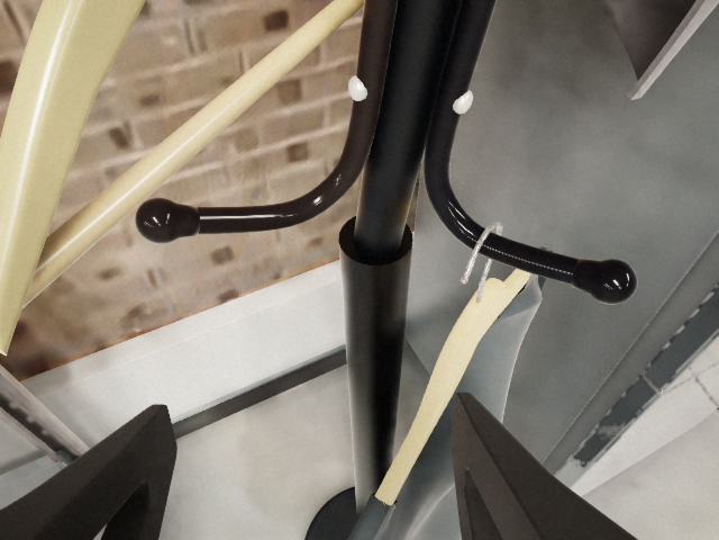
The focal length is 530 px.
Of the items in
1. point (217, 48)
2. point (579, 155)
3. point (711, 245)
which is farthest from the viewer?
point (217, 48)

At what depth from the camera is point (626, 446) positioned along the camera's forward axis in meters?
0.852

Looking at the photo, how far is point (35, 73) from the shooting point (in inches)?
4.92

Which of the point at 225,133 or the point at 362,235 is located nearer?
the point at 362,235

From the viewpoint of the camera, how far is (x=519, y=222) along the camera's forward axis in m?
0.771

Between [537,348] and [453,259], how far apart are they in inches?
9.42

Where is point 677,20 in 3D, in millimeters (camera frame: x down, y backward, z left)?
(-140, -298, -180)

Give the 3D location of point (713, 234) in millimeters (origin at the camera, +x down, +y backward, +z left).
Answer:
(-33, -499, -335)

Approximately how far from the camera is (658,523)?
1.148 meters

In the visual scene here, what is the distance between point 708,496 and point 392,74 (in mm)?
1348

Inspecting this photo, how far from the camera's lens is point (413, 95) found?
25.3cm

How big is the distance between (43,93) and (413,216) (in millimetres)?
1099

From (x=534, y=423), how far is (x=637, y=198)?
1.715 ft

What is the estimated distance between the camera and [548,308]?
0.783m

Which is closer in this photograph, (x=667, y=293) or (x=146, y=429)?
(x=146, y=429)

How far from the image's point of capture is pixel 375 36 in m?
0.229

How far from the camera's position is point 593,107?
1.880ft
